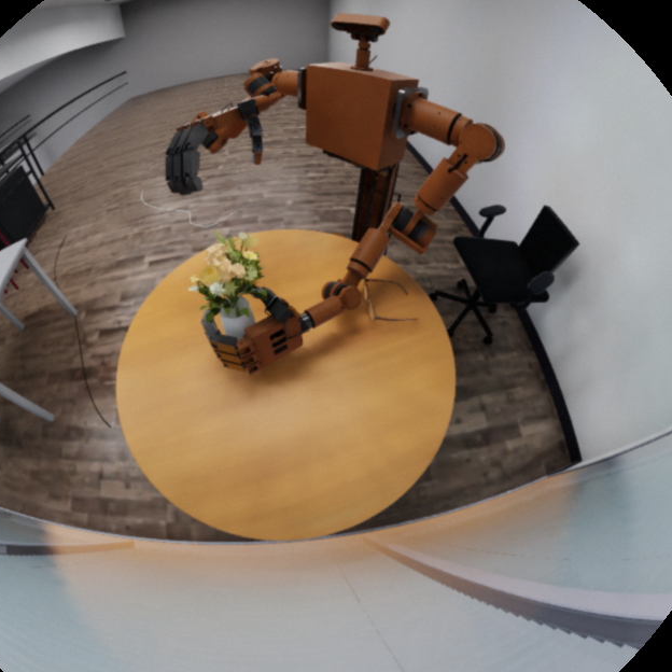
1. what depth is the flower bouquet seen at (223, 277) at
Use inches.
22.2
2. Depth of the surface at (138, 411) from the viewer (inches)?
26.7
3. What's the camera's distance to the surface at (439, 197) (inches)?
27.9
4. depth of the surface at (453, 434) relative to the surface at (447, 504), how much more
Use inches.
7.8
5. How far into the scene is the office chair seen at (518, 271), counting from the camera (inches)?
59.1
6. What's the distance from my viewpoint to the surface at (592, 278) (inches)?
50.0
